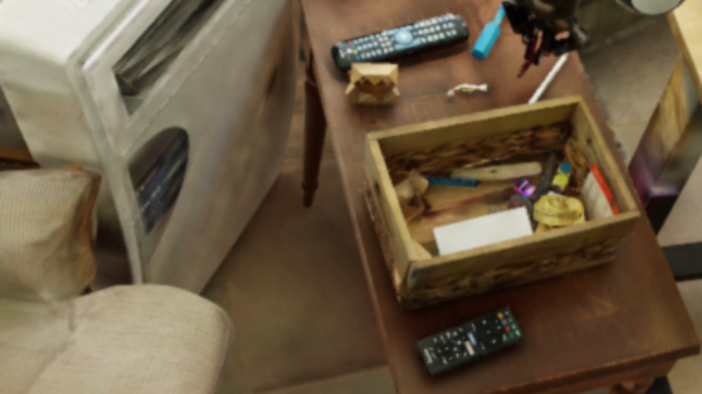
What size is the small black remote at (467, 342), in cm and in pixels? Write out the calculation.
Actual size ~ 13.1 cm
Endpoints: (421, 360), (518, 323)
Apparent size = sqrt((518 - 421)**2 + (360 - 323)**2) = 104 px
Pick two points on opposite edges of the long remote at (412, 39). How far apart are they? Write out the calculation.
Actual size ~ 20.7 cm
Endpoints: (333, 60), (466, 26)
Apparent size = sqrt((466 - 333)**2 + (60 - 26)**2) = 137 px
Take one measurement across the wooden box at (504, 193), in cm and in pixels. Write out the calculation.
Actual size ~ 31.9 cm
Endpoints: (373, 224), (618, 168)
Apparent size = sqrt((618 - 373)**2 + (224 - 168)**2) = 251 px
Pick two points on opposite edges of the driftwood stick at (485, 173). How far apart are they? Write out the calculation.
Actual size ~ 12.8 cm
Endpoints: (449, 177), (542, 168)
Apparent size = sqrt((542 - 449)**2 + (177 - 168)**2) = 93 px
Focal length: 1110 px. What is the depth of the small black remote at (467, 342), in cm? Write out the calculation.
Distance from the camera = focal length * actual size / apparent size = 1110 * 13.1 / 104 = 139.8 cm
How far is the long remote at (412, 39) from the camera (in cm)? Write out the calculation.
Distance from the camera = focal length * actual size / apparent size = 1110 * 20.7 / 137 = 167.7 cm
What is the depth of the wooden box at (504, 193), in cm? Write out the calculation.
Distance from the camera = focal length * actual size / apparent size = 1110 * 31.9 / 251 = 141.1 cm
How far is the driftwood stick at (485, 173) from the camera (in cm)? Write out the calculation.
Distance from the camera = focal length * actual size / apparent size = 1110 * 12.8 / 93 = 152.8 cm
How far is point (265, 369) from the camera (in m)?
1.902
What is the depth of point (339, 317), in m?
1.981
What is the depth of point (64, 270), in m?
1.407
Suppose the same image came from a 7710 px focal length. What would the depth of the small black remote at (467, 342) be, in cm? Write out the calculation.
Distance from the camera = focal length * actual size / apparent size = 7710 * 13.1 / 104 = 971.2 cm
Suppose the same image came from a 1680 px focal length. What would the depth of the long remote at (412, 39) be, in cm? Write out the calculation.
Distance from the camera = focal length * actual size / apparent size = 1680 * 20.7 / 137 = 253.8 cm
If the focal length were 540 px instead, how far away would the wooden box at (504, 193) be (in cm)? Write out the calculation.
Distance from the camera = focal length * actual size / apparent size = 540 * 31.9 / 251 = 68.6 cm
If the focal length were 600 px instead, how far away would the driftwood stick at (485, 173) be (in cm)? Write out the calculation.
Distance from the camera = focal length * actual size / apparent size = 600 * 12.8 / 93 = 82.6 cm
